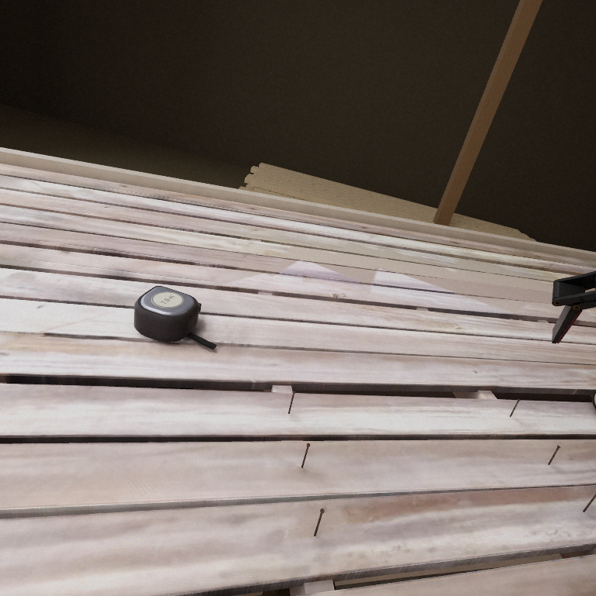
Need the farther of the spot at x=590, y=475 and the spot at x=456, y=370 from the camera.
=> spot at x=456, y=370
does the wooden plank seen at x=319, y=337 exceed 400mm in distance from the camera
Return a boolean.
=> true
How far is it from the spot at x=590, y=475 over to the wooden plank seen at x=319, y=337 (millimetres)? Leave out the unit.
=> 408
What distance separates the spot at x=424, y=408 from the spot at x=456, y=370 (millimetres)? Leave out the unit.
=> 133
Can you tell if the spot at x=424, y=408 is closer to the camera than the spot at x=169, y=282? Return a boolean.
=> true
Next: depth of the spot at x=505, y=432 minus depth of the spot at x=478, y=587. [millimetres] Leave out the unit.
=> 185
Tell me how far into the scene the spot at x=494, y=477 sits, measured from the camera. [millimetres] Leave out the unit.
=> 468
